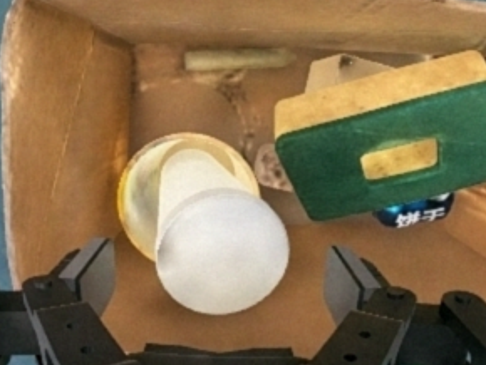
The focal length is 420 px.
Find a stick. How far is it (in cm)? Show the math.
Position in the image: (223, 57)
Edges: (184, 61), (296, 56)
Size in pixels = √((296 − 184)² + (61 − 56)²) = 112 px
Actual size ≈ 7.2 cm
Distance = focal length × actual size / size in pixels = 420 × 7.2 / 112 = 27.0 cm
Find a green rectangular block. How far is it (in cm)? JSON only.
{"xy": [446, 113], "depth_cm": 16.8}
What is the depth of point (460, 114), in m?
0.168
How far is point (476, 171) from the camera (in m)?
0.192
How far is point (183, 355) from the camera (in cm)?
7.5
